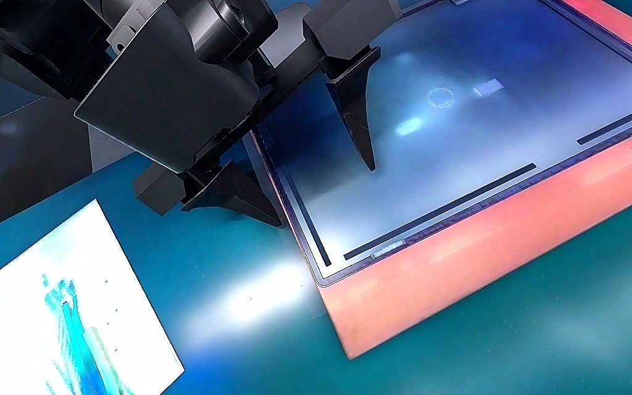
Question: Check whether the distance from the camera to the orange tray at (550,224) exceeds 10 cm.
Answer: Yes

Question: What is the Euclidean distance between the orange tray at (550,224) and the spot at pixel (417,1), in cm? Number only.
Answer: 184.2

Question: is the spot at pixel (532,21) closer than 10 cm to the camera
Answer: No

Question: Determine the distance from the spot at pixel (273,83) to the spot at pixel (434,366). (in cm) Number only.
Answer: 22.8

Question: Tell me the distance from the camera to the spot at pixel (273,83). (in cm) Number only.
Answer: 12.6

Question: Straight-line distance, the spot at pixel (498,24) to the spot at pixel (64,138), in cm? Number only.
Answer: 77.7

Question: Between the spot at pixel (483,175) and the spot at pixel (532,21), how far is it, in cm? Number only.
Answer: 19.9

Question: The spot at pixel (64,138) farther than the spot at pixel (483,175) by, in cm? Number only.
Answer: 27.2

